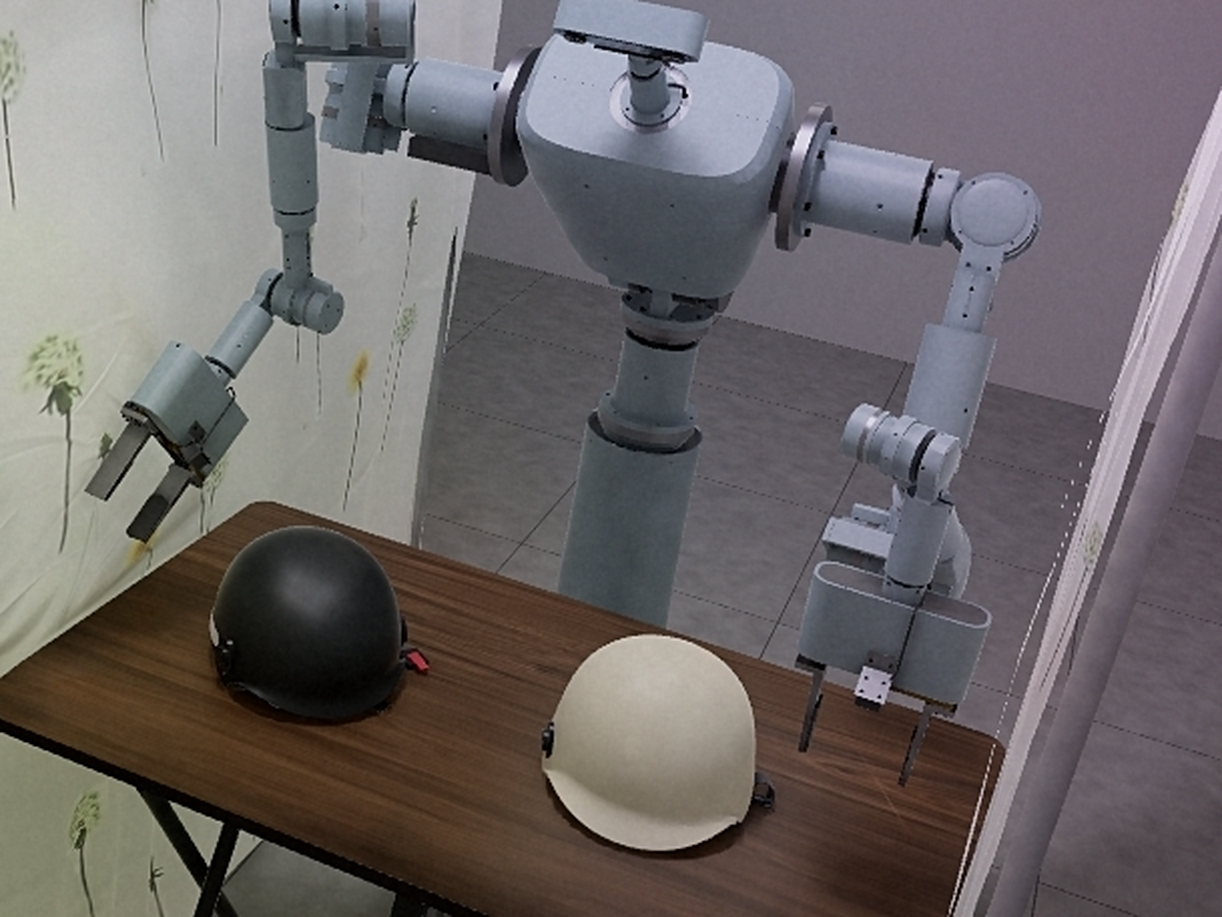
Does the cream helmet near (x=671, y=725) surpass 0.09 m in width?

yes

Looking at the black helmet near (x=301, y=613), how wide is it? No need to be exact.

0.2 m

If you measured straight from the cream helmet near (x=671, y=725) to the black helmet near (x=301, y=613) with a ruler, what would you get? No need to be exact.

0.4 m

